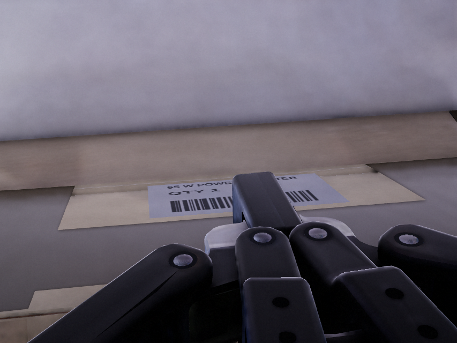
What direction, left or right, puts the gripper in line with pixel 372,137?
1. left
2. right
2. right
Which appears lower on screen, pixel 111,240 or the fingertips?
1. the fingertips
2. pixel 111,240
2. pixel 111,240
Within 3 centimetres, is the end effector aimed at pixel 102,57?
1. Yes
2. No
2. No
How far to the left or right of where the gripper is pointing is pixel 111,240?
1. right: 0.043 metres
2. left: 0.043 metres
2. left: 0.043 metres
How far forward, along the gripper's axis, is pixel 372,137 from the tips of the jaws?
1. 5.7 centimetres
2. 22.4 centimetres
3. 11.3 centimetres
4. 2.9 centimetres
3. 11.3 centimetres
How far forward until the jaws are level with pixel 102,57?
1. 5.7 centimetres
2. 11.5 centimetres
2. 11.5 centimetres
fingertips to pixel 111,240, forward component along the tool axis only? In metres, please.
0.018 metres
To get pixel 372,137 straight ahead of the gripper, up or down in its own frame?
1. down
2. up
1. down
